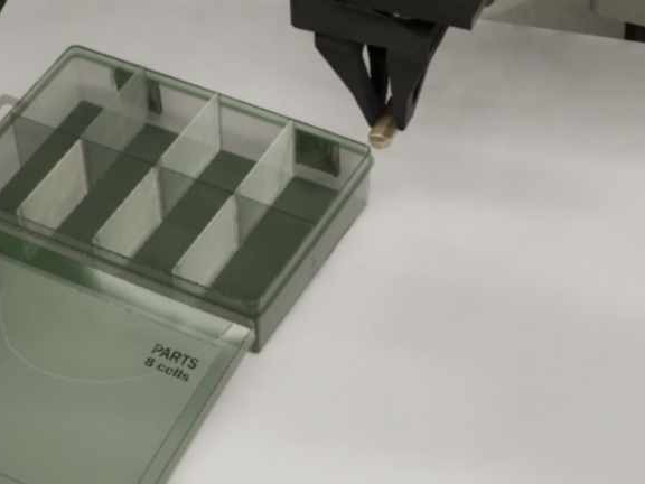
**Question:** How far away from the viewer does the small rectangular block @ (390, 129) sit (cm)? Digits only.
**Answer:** 108.7

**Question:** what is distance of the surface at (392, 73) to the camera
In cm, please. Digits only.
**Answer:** 103.9

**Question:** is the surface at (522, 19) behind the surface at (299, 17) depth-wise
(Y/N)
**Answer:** Y

